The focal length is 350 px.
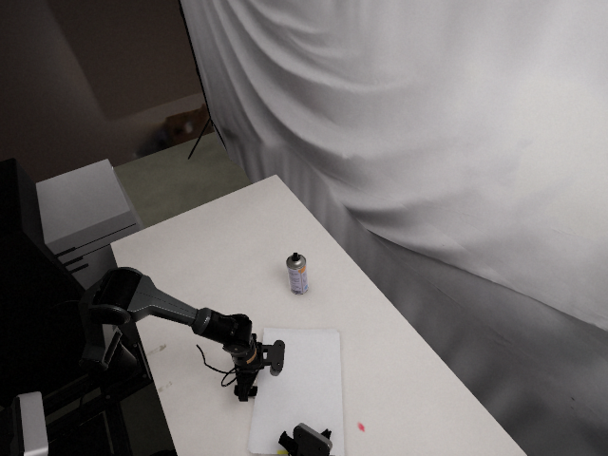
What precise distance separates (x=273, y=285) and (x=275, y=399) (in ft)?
1.161

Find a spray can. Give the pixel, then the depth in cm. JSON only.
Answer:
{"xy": [301, 274], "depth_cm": 103.3}

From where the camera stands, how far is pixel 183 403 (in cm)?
89.9

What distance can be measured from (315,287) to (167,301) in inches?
21.15

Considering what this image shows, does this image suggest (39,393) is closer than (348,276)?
Yes

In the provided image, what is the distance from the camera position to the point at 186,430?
2.802ft

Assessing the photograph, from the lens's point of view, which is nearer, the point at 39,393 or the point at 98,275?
the point at 39,393

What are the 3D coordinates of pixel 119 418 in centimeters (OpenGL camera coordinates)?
(-47.5, -49.0, -90.3)

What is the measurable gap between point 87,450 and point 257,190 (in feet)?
3.276

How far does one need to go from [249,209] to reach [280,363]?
2.352ft

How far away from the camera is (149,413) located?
5.237 ft

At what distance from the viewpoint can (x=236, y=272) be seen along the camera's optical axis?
3.892ft

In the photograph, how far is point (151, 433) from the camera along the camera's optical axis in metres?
1.538

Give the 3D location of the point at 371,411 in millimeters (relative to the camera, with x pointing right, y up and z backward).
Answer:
(166, -450, -859)

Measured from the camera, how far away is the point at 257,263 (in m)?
1.207

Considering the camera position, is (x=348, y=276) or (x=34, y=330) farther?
(x=34, y=330)

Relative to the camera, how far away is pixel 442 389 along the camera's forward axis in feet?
2.904

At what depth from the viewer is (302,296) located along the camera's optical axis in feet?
3.616
